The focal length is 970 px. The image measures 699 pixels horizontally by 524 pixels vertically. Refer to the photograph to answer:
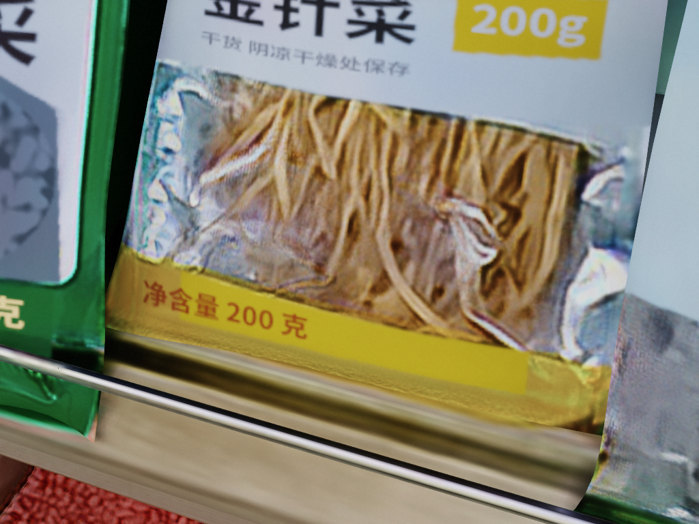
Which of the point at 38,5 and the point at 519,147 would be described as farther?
the point at 38,5

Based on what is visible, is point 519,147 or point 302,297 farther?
point 302,297

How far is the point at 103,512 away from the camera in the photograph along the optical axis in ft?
2.833

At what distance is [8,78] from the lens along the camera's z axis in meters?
0.390

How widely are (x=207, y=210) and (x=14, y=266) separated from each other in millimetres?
81

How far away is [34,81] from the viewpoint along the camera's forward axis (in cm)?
39.1

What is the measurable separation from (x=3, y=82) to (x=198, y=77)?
0.078 m

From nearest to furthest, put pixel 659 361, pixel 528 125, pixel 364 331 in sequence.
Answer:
pixel 659 361 → pixel 528 125 → pixel 364 331

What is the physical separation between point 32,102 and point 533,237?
0.206 metres

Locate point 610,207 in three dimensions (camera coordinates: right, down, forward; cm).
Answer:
(9.7, -2.0, 36.0)

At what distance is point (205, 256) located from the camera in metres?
0.409

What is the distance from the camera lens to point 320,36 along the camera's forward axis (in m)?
0.372

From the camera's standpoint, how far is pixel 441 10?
358 millimetres

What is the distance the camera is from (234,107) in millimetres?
399

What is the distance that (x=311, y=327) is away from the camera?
39.1cm

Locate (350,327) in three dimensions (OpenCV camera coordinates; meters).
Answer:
(0.000, 0.026, 0.384)

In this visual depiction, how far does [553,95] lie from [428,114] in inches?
1.82

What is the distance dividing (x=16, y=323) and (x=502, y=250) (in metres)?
0.196

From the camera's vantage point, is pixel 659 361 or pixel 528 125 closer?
pixel 659 361

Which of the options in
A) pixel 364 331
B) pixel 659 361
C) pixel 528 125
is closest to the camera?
pixel 659 361

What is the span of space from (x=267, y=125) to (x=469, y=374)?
12.7 cm

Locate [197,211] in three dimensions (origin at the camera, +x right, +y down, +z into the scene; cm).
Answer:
(-6.5, -2.1, 41.3)

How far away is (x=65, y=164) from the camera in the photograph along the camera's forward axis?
0.392 metres
